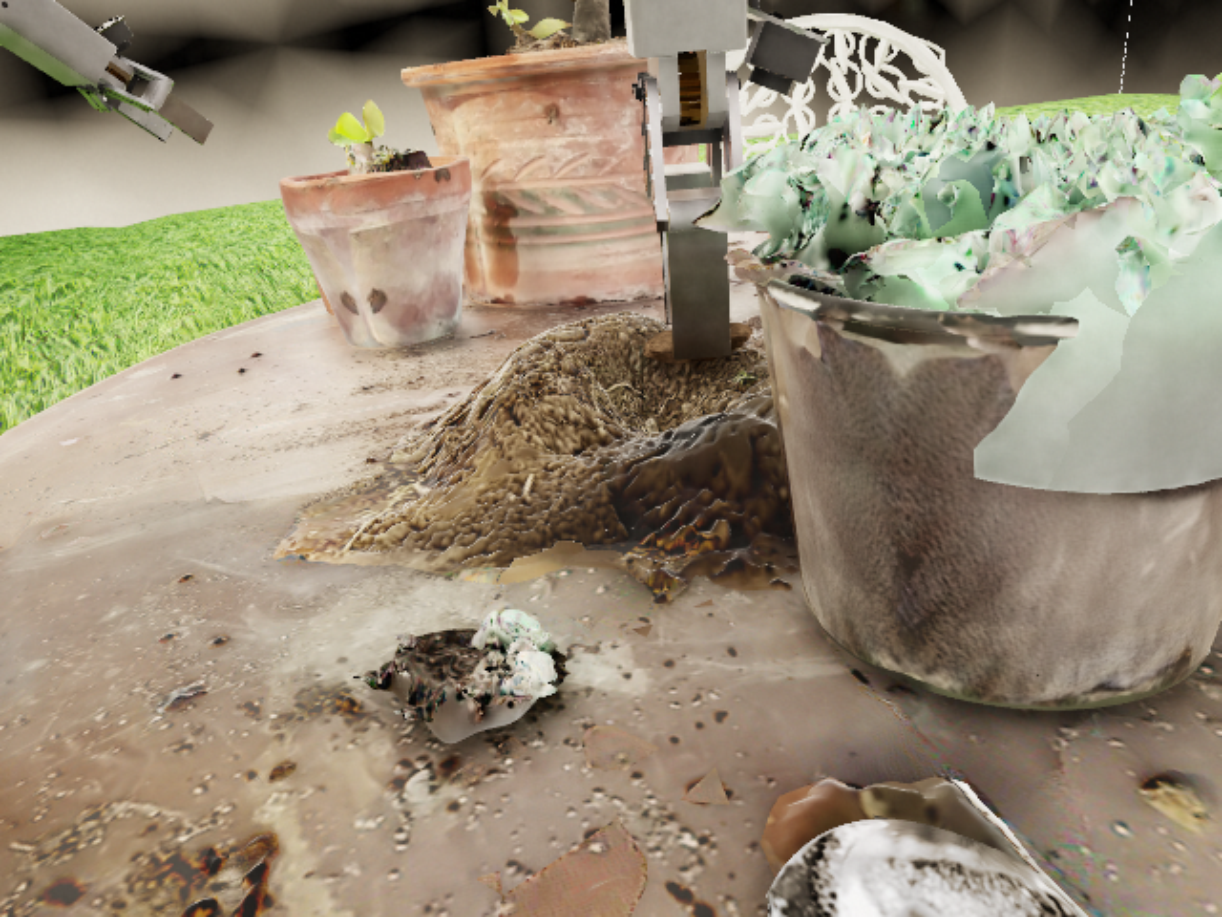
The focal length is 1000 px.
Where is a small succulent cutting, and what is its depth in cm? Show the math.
Position in the image: (457, 677)
Edges: (399, 698), (556, 643)
Span in pixels = √((556 - 399)² + (698 - 643)²) = 166 px
Physical span ≈ 4.6 cm
Depth = focal length × physical span / span in pixels = 1000 × 4.6 / 166 = 27.7 cm
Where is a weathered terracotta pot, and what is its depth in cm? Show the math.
Position in the image: (380, 255)
Edges: (375, 149), (375, 349)
Span in pixels = 349 - 149 = 200 px
Physical span ≈ 11.7 cm
Depth = focal length × physical span / span in pixels = 1000 × 11.7 / 200 = 58.5 cm
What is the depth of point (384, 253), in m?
0.573
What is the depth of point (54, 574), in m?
0.379
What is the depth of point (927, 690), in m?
0.260
